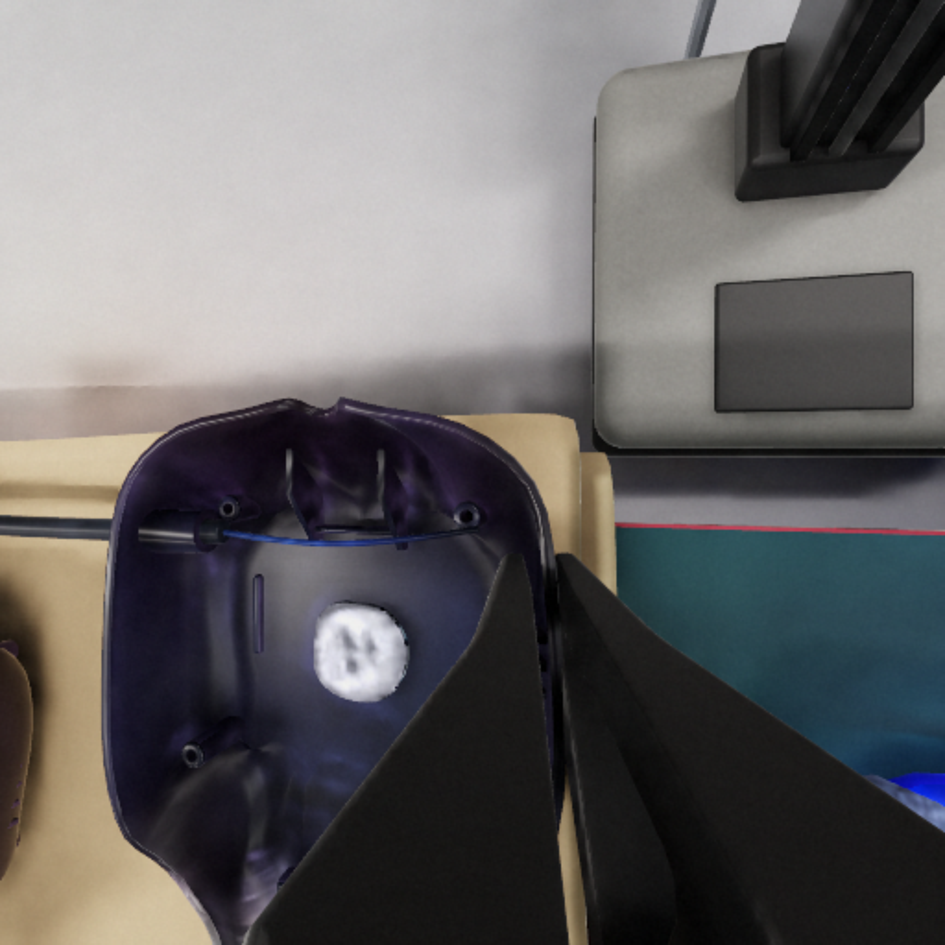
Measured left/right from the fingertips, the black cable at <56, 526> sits 0.105 m to the left.
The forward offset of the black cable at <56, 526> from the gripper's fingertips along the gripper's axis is 0.026 m.
